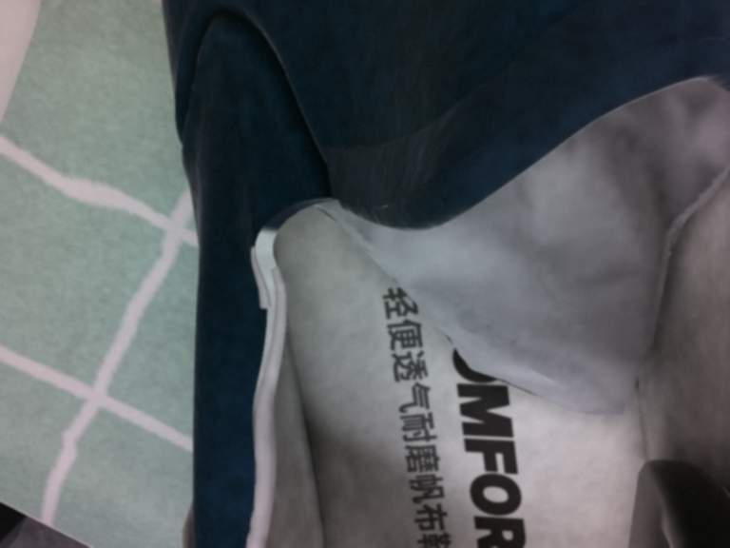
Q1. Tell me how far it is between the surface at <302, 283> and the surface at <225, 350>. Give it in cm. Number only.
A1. 3.9

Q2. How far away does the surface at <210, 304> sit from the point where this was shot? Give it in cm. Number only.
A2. 9.6

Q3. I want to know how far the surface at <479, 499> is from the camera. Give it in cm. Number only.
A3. 13.6

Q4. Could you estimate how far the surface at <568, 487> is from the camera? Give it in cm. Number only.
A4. 13.4

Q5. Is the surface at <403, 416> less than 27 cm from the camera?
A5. Yes

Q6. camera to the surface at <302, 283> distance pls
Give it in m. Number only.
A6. 0.132

